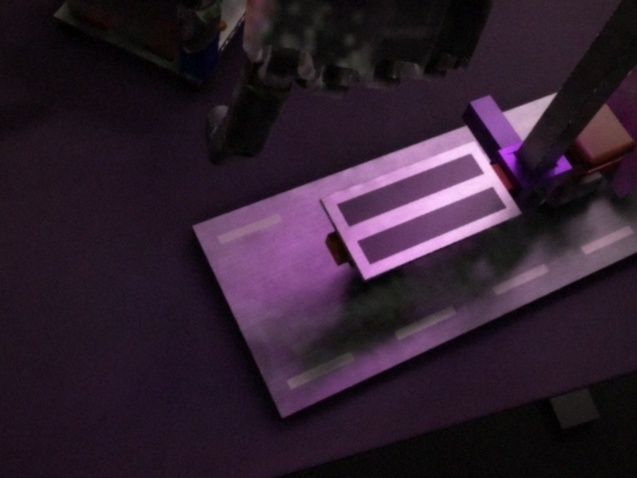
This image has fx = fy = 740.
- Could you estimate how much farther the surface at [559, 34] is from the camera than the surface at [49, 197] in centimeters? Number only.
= 11
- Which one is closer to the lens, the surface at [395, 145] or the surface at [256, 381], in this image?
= surface at [256, 381]
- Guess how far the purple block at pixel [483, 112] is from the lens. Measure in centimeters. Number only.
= 40
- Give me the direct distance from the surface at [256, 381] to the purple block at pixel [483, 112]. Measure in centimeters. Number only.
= 19
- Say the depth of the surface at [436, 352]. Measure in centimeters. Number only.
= 39
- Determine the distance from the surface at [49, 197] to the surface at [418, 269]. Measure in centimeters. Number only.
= 20
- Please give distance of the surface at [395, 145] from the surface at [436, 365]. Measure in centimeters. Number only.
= 14
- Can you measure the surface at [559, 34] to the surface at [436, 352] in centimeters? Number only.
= 25
